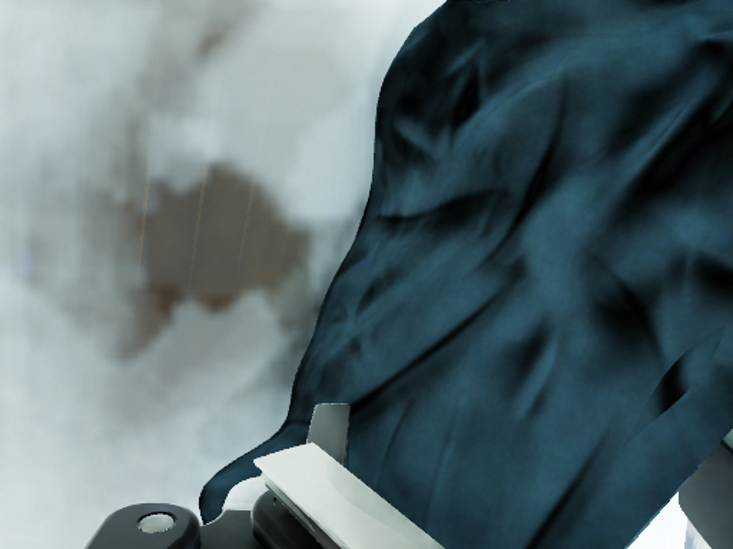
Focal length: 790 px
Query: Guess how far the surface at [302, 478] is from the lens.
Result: 109 millimetres.
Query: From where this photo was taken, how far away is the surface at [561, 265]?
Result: 151 millimetres.
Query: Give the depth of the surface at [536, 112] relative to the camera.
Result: 160 millimetres.
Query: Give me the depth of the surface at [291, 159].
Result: 178 millimetres.
